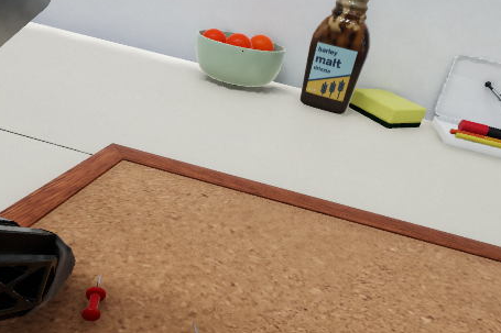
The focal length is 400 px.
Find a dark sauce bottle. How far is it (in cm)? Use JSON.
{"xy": [342, 62], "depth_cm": 51.1}
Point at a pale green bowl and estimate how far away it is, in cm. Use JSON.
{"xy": [241, 69], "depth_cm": 53.3}
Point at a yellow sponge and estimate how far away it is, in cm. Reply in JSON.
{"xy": [381, 100], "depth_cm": 54.8}
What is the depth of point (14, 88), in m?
0.40
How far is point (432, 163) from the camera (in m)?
0.45
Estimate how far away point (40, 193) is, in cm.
22.2
